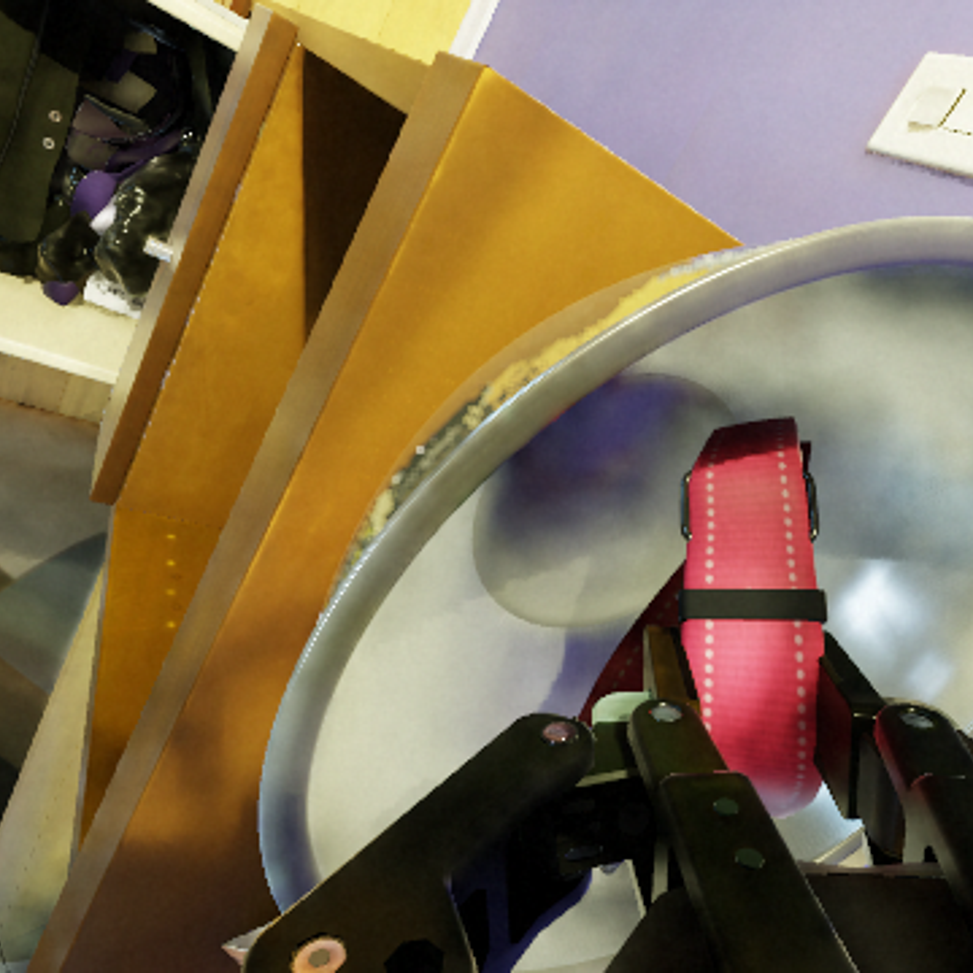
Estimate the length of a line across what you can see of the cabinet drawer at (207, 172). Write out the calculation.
Real span ≈ 34.6 cm
Endpoints: (91, 472), (271, 11)
Apparent span = √((271 − 91)² + (472 − 11)²) = 495 px
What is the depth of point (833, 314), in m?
0.176
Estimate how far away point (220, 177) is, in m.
0.468
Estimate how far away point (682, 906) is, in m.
0.087
